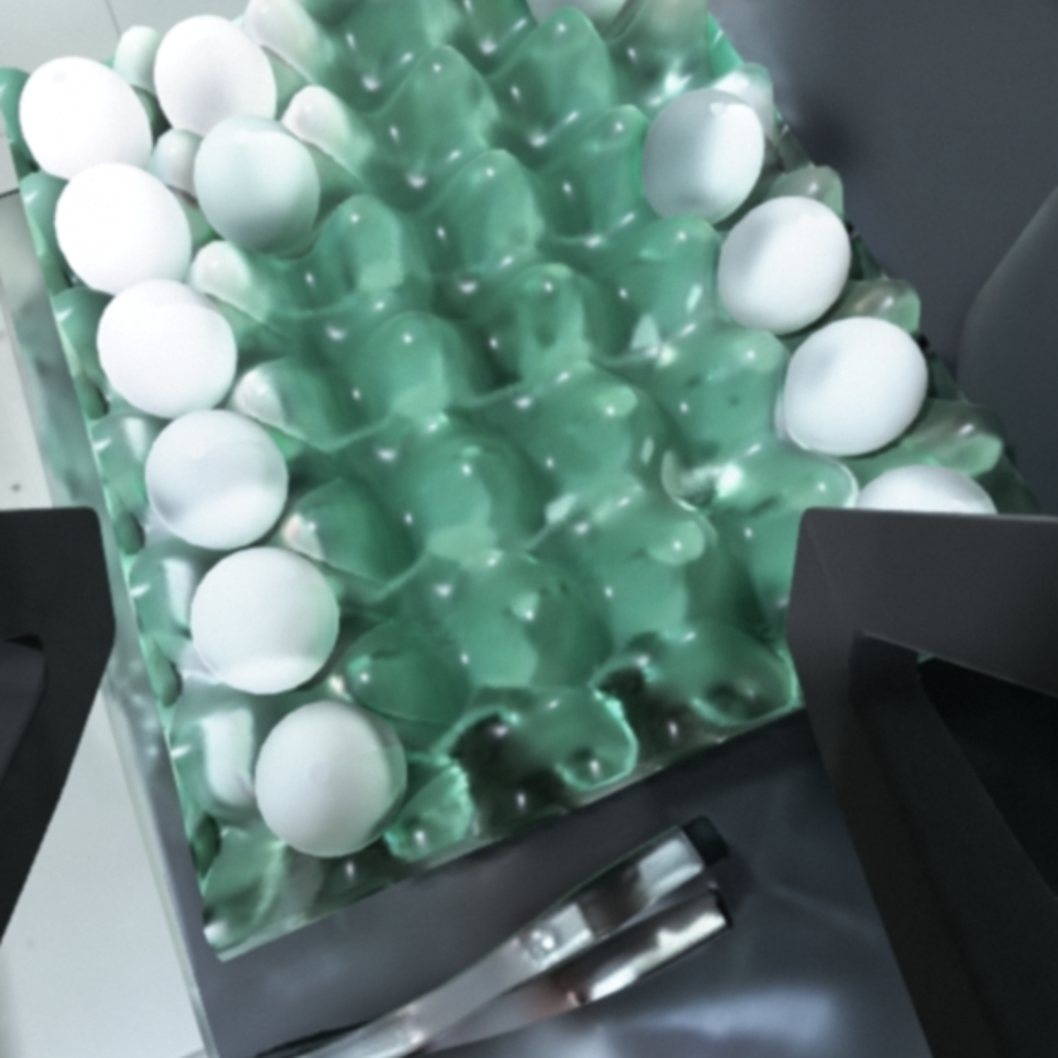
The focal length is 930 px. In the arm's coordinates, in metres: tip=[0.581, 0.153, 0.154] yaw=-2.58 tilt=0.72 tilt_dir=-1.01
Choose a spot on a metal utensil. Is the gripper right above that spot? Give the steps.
Metal utensil: at (556, 933)
Going straight down, the gripper lands at: (460, 742)
Gap right in the picture ≈ 0.032 m
Gap up in the picture ≈ -0.059 m
Picture right, in the arm's axes = (cos(yaw), sin(yaw)) = (cos(-2.58), sin(-2.58)) = (-0.846, -0.533)
Picture up, in the arm's axes = (-sin(yaw), cos(yaw)) = (0.533, -0.846)
Move = gap right · picture right + gap up · picture up = 0.032 · (-0.846, -0.533) + (-0.059) · (0.533, -0.846) = (-0.059, 0.033) m
Goal = tip + move = (0.581, 0.153) + (-0.059, 0.033) = (0.522, 0.186) m
Length of the move = √((-0.059)² + 0.033²) = 0.068 m
Lined up (within 0.02 m)? 0.068 ≥ 0.02, so no
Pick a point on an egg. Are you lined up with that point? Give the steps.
Egg: at (179, 361)
Going straight down, the gripper lands at: (460, 742)
Gap right in the picture ≈ -0.087 m
Gap up in the picture ≈ 0.110 m
Picture right, in the arm's axes = (cos(yaw), sin(yaw)) = (cos(-2.58), sin(-2.58)) = (-0.846, -0.533)
Picture up, in the arm's axes = (-sin(yaw), cos(yaw)) = (0.533, -0.846)
Move = gap right · picture right + gap up · picture up = -0.087 · (-0.846, -0.533) + 0.110 · (0.533, -0.846) = (0.132, -0.047) m
Goal = tip + move = (0.581, 0.153) + (0.132, -0.047) = (0.713, 0.106) m
Length of the move = √(0.132² + (-0.047)²) = 0.140 m
Lined up (within 0.02 m)? 0.140 ≥ 0.02, so no
